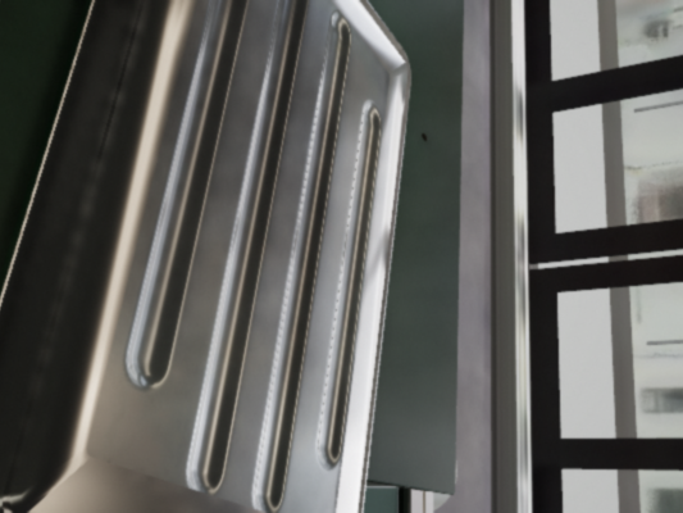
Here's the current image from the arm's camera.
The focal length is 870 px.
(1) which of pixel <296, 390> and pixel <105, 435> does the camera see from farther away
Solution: pixel <296, 390>
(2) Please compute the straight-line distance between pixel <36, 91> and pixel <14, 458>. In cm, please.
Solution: 12.1
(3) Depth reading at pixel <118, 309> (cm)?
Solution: 29.8
